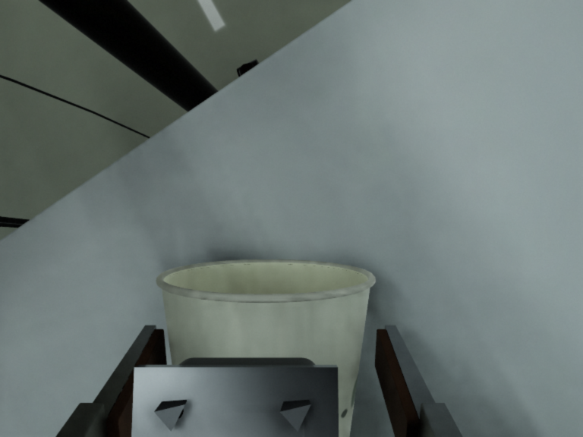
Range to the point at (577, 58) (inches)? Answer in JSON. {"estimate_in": 7.3}
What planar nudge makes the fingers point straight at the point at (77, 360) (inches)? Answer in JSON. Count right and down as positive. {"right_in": -3.6, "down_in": 1.3}
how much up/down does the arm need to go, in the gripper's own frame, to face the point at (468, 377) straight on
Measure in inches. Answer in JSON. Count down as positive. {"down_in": 0.8}
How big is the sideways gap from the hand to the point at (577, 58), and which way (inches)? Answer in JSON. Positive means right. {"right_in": 4.6}
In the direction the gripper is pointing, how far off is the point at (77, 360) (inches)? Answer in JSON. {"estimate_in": 1.7}
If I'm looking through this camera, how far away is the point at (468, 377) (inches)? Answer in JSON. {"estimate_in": 7.3}
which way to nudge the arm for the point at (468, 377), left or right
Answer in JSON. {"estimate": "right"}
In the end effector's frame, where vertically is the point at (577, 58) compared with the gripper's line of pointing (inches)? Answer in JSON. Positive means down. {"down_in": -3.8}
